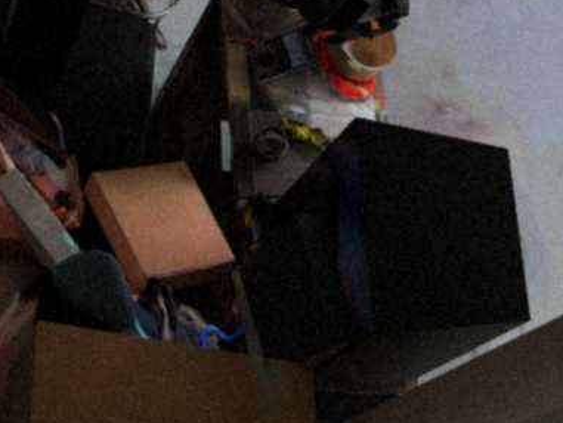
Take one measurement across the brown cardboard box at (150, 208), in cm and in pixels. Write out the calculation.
Physical size ≈ 33.7 cm
Endpoints: (129, 167), (190, 285)
Apparent size = sqrt((190 - 129)^2 + (285 - 167)^2) = 133 px
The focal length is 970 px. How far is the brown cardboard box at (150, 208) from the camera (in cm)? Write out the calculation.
Depth = focal length * physical size / apparent size = 970 * 33.7 / 133 = 245.8 cm
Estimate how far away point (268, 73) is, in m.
2.646
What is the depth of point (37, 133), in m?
2.338
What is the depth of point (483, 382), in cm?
194.9
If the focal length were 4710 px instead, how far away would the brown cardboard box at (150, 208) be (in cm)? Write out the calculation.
Depth = focal length * physical size / apparent size = 4710 * 33.7 / 133 = 1193.4 cm
